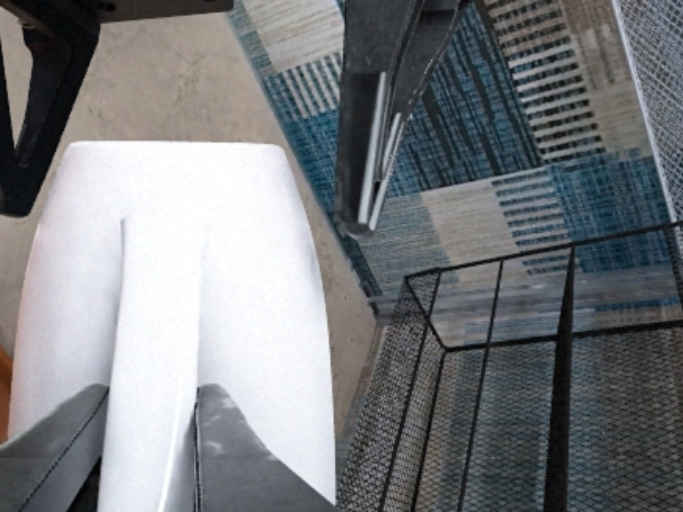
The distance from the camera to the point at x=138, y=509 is 0.092 metres.
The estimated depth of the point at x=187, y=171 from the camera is 0.122 metres.
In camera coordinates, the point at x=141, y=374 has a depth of 0.101 metres.
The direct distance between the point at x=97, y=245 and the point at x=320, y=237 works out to 0.640 metres.
